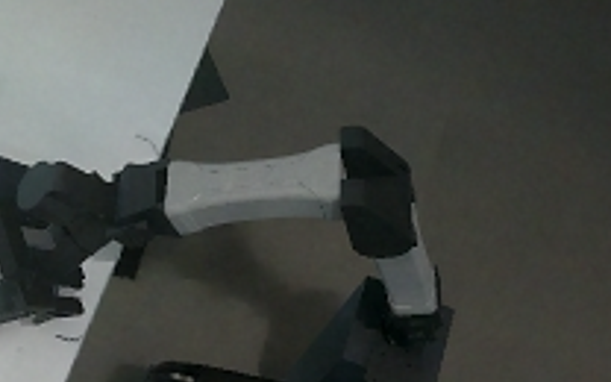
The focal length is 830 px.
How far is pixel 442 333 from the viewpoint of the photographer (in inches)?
48.55

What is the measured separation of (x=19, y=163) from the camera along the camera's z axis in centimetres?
112.5

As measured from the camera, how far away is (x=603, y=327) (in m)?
2.145

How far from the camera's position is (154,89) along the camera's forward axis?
4.069 feet

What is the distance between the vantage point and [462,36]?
2507 mm

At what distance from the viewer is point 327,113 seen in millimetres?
2257

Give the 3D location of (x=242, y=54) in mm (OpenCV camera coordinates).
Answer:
(-177, -365, 2283)

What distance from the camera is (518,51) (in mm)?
2532

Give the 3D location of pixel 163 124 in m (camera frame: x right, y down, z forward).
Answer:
(-0.211, -0.096, 1.214)

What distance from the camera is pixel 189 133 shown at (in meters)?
2.119

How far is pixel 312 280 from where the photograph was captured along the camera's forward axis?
2003mm
